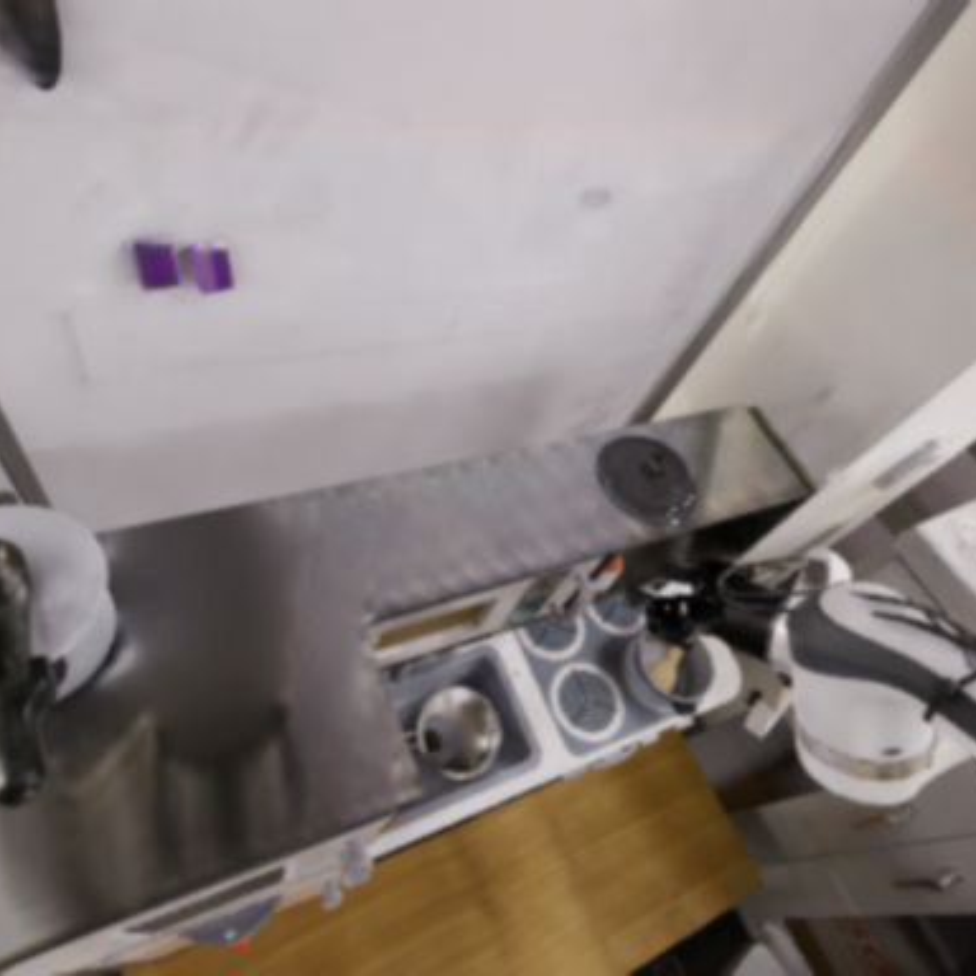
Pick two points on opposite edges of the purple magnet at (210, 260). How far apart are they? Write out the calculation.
Physical span ~ 5.0 cm
Edges: (206, 241), (217, 292)
Span in pixels = sqrt((217 - 206)**2 + (292 - 241)**2) = 52 px
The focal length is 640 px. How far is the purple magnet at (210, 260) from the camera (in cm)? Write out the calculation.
Depth = focal length * physical span / span in pixels = 640 * 5.0 / 52 = 61.5 cm
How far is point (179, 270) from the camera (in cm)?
60.6
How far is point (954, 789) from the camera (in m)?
1.08
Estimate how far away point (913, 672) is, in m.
0.42
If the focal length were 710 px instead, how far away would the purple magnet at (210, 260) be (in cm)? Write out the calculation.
Depth = focal length * physical span / span in pixels = 710 * 5.0 / 52 = 68.3 cm
